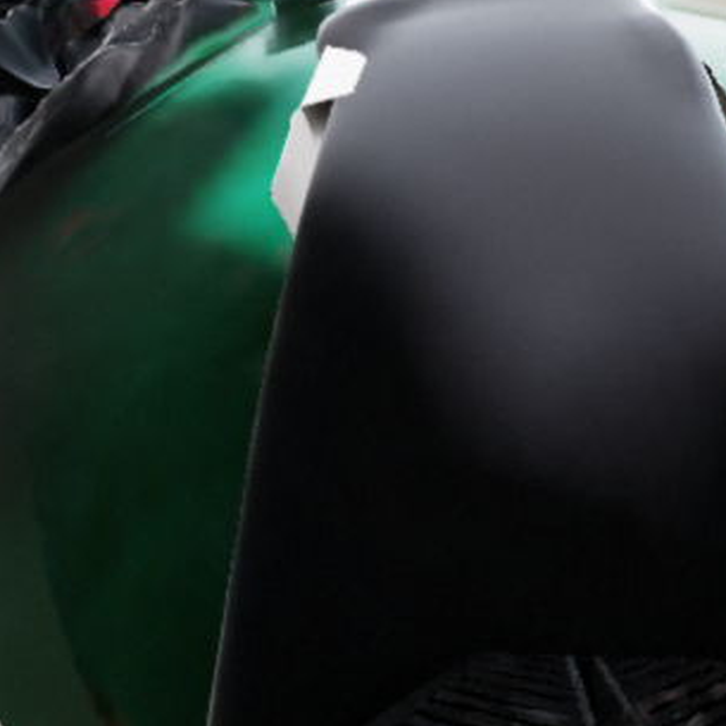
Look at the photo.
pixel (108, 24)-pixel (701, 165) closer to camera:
pixel (701, 165)
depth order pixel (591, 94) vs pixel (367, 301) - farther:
pixel (591, 94)
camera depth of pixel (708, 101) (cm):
13.2
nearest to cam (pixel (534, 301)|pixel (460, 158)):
pixel (534, 301)
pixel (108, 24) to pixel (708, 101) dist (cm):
44.5
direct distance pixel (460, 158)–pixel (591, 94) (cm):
4.4
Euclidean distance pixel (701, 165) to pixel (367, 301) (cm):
8.0
